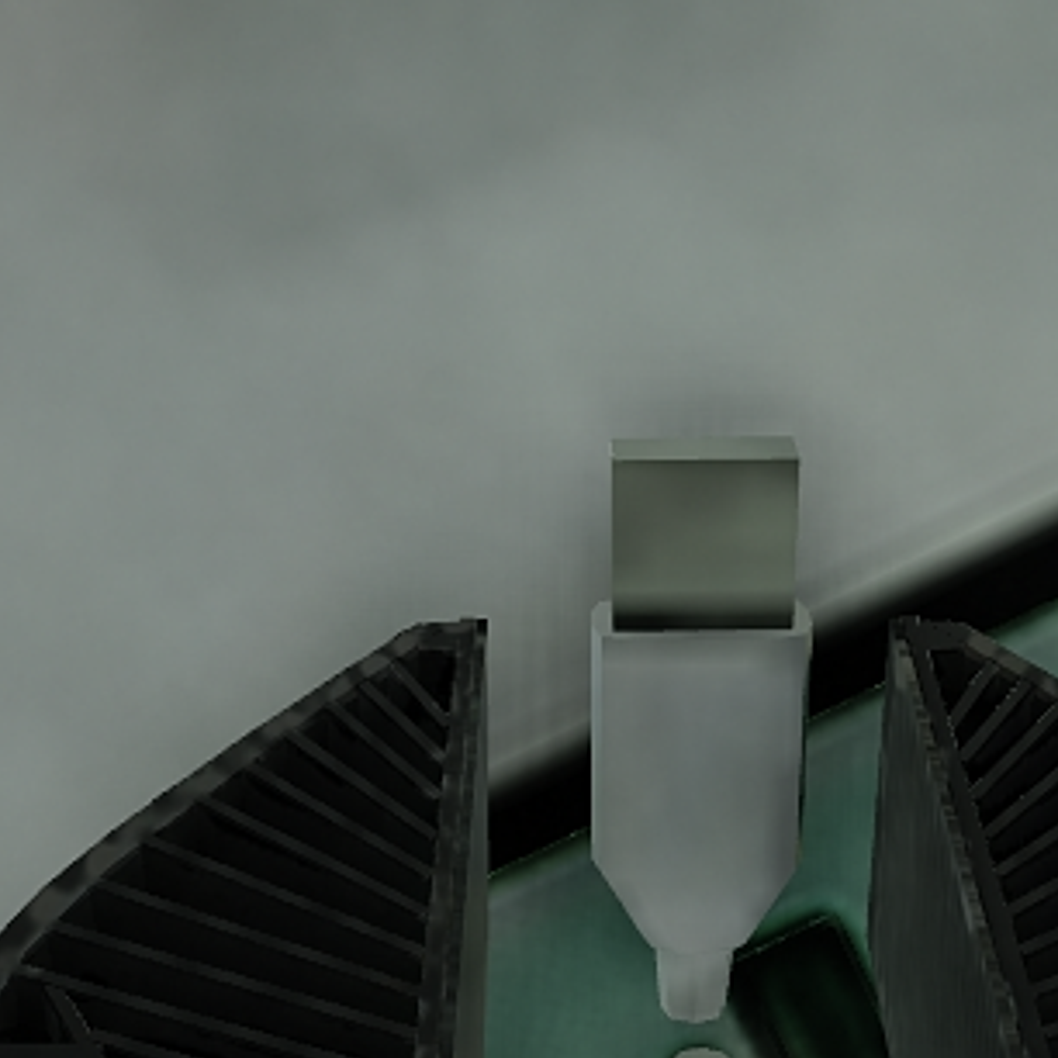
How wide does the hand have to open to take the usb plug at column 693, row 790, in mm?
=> 14 millimeters.
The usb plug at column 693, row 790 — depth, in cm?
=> 13.9 centimeters.
